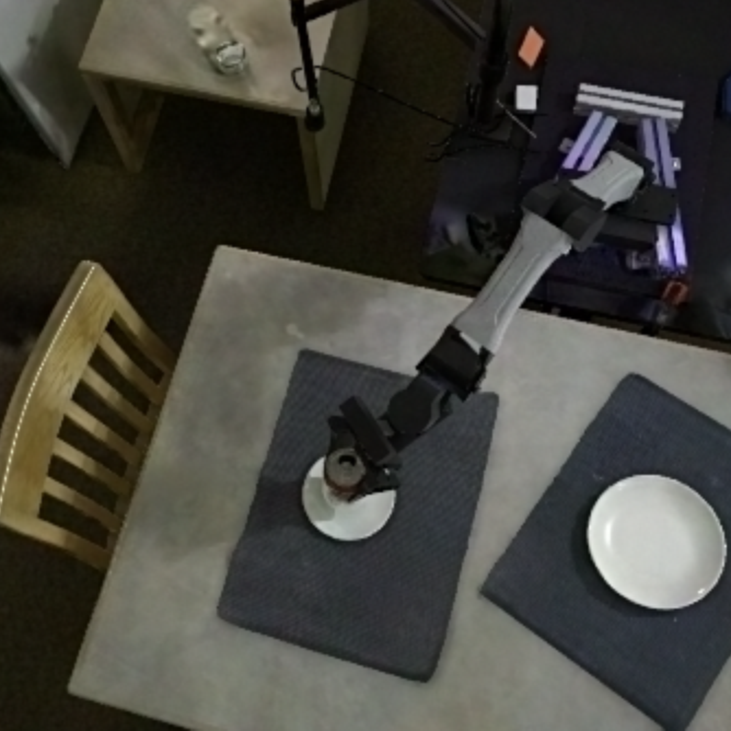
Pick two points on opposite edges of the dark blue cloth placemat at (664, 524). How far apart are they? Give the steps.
Real size ≈ 43.0 cm
Opposite edges: (579, 664), (725, 427)
Apparent size = √((725 − 579)² + (664 − 427)²) = 278 px
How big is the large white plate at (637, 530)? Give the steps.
Real size ≈ 19.3 cm
Opposite edges: (611, 586), (701, 497)
Apparent size = √((701 − 611)² + (586 − 497)²) = 127 px
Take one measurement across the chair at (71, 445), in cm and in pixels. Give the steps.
Real size ≈ 41.0 cm
Opposite edges: (40, 542), (122, 295)
Apparent size = √((122 − 40)² + (542 − 295)²) = 260 px
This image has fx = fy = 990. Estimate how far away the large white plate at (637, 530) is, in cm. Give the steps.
Depth = focal length × real size ÷ apparent size = 990 × 19.3 ÷ 127 = 150.4 cm
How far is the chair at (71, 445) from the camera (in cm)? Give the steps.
Depth = focal length × real size ÷ apparent size = 990 × 41.0 ÷ 260 = 156.1 cm
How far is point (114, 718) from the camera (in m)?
2.117
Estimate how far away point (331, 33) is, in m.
2.252
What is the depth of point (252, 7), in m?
2.279
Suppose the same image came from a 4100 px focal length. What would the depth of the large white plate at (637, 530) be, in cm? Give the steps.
Depth = focal length × real size ÷ apparent size = 4100 × 19.3 ÷ 127 = 623.1 cm
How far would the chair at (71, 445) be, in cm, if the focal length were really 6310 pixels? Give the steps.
Depth = focal length × real size ÷ apparent size = 6310 × 41.0 ÷ 260 = 995.0 cm
